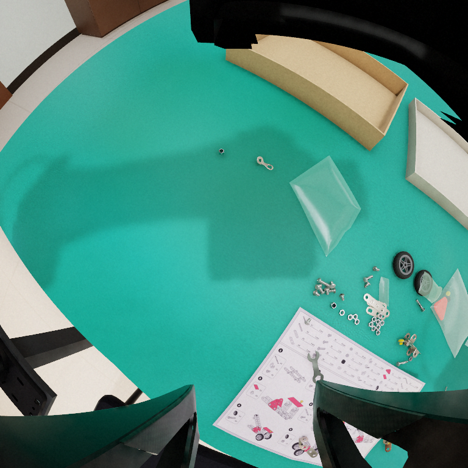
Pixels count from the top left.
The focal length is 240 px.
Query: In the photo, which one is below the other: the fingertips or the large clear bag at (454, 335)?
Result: the fingertips
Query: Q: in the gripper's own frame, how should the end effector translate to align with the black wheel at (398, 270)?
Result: right by 0.20 m, up by 0.03 m
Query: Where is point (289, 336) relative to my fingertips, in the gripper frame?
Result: right by 0.05 m, down by 0.03 m, forward by 0.16 m
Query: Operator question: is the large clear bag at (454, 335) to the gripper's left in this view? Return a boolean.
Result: false
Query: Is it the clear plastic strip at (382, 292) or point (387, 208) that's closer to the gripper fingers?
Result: the clear plastic strip at (382, 292)
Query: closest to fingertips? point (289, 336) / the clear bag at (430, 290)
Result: point (289, 336)
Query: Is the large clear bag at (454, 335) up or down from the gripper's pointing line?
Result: down
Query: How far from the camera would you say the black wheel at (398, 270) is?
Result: 0.24 m
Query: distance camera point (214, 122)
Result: 0.29 m
